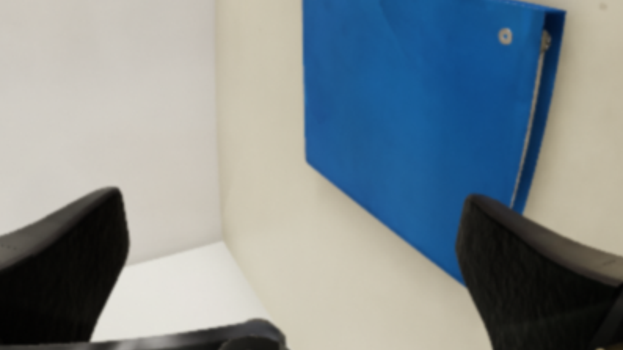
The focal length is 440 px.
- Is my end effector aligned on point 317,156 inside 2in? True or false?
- False
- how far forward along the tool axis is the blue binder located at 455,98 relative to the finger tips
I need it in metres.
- 0.083m in the pointing direction.
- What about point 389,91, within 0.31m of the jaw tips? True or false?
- True
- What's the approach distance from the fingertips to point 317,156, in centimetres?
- Approx. 20.0cm.
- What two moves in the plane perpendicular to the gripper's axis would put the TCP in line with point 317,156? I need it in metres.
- It's 0.015m to the right and 0.066m down.
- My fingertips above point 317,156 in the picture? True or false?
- False.
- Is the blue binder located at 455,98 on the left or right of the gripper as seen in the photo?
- Right, I think.
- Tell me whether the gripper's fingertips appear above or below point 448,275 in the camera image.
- The gripper's fingertips appear above point 448,275 in the camera image.
